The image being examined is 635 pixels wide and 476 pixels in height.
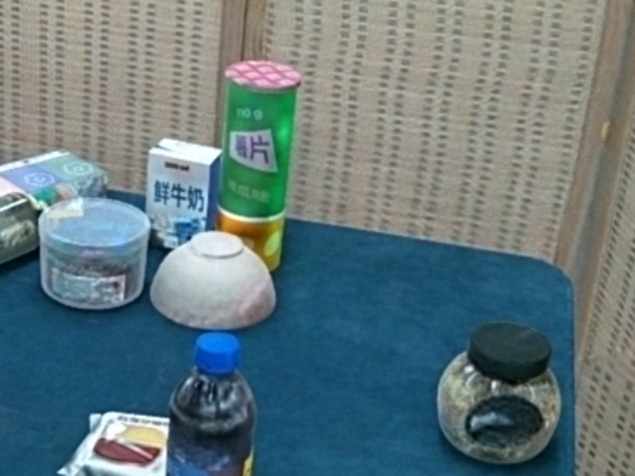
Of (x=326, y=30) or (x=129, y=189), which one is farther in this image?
(x=129, y=189)

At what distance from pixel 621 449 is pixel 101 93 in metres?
0.764

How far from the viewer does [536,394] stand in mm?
1075

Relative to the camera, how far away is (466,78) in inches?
62.99

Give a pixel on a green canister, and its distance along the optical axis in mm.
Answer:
(260, 204), 1309 mm

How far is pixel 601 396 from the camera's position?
1650mm

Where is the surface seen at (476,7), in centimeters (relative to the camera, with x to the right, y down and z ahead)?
(17.8, -25.9, 156.5)

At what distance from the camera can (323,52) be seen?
64.48 inches

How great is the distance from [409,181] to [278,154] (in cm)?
40.6

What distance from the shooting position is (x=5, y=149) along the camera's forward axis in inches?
69.25

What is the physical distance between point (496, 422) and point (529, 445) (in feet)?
0.121

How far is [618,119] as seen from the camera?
61.16 inches

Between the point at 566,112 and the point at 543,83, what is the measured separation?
42 mm

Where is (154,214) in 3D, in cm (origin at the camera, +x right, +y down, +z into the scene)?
(-16.2, -2.4, 134.9)

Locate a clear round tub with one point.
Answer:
[112, 281]

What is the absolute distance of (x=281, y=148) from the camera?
129.3 centimetres

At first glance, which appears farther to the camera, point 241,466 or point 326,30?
point 326,30

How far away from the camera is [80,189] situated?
1.417 metres
